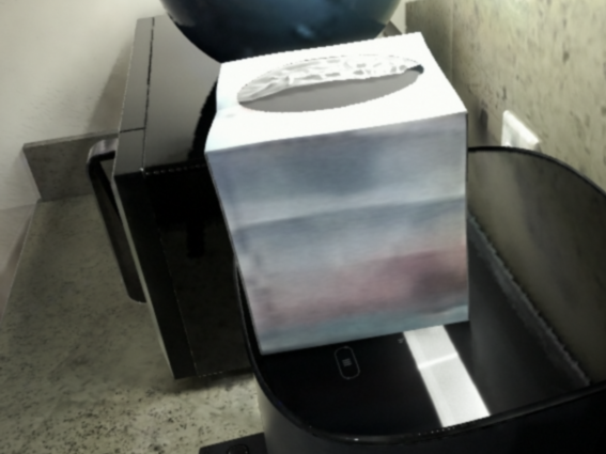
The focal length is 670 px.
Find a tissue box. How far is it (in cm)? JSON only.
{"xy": [309, 163], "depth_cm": 31.0}
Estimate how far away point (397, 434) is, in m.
0.32
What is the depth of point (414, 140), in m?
0.31
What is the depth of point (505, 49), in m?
0.65
